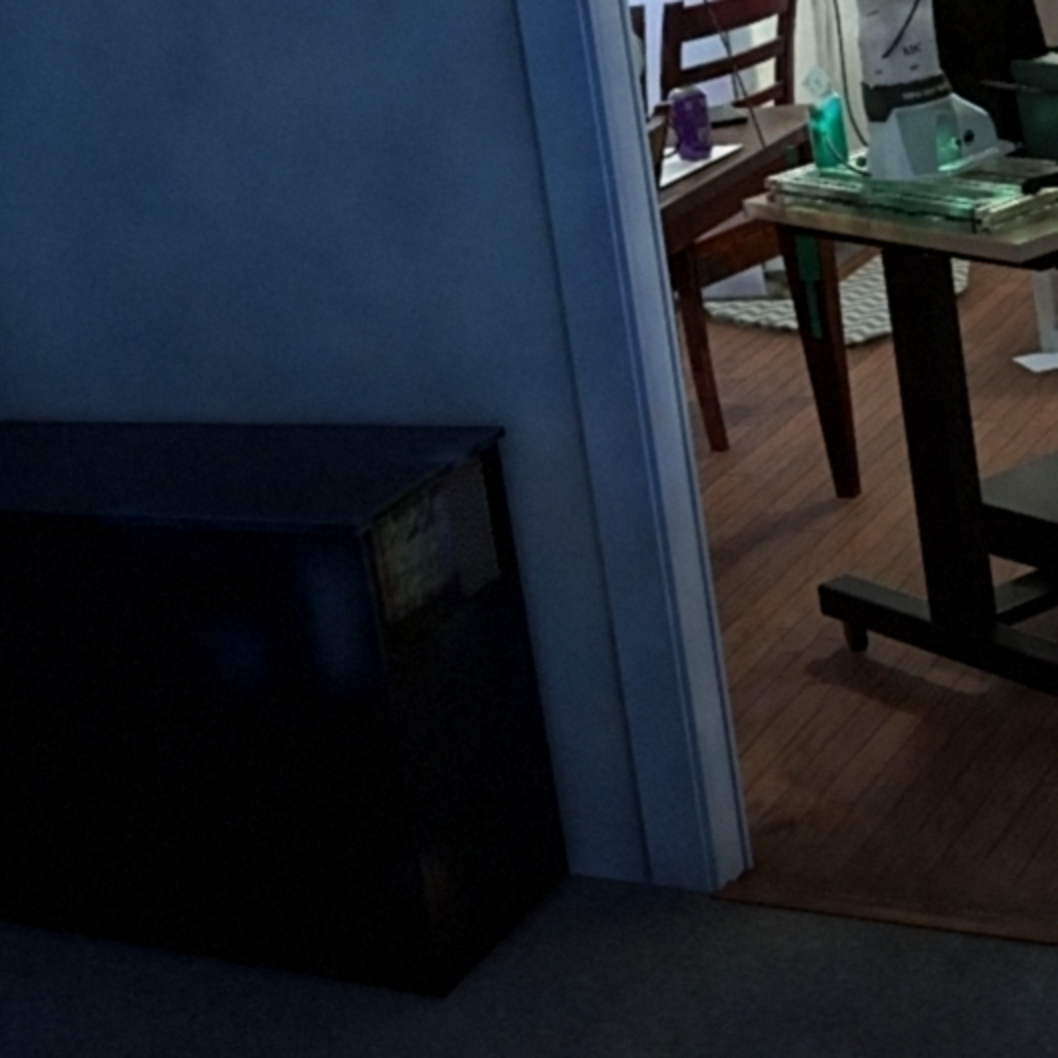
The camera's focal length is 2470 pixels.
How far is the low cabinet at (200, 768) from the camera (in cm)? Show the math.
Physical span ≈ 73.9 cm
Edge pixels: (199, 955), (204, 422)
Span in pixels = √((204 − 199)² + (955 − 422)²) = 533 px
Distance = focal length × physical span / span in pixels = 2470 × 73.9 / 533 = 342.5 cm
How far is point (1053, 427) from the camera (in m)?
4.97
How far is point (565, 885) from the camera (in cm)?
344.2
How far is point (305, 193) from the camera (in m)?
3.41
